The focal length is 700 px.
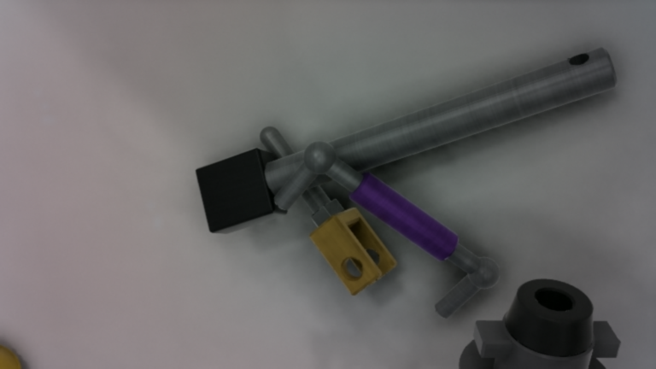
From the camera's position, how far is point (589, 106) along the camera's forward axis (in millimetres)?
204

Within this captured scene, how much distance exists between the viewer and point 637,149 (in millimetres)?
202

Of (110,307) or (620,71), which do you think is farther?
(110,307)

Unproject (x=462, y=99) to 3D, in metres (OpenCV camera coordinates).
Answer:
(0.039, -0.025, 0.202)

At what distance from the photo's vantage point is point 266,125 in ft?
0.78

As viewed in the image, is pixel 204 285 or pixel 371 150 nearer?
pixel 371 150

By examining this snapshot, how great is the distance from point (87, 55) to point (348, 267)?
0.12m

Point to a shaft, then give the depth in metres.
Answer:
(474, 108), 0.199 metres

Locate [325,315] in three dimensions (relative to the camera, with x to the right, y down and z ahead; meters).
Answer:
(-0.001, 0.046, 0.248)

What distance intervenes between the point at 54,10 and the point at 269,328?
0.14 m

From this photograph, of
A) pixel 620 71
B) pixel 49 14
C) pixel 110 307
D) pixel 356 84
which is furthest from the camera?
pixel 110 307

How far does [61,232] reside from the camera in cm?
27.7

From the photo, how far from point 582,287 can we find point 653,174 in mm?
41

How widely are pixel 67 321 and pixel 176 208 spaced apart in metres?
0.07

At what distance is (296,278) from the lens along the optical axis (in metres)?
0.25

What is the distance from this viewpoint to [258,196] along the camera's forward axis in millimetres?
218

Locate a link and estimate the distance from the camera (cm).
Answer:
(407,219), 20.9 cm

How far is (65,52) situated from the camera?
0.26 metres

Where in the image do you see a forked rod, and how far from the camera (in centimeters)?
(342, 225), 21.7 centimeters

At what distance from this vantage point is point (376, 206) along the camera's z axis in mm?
207
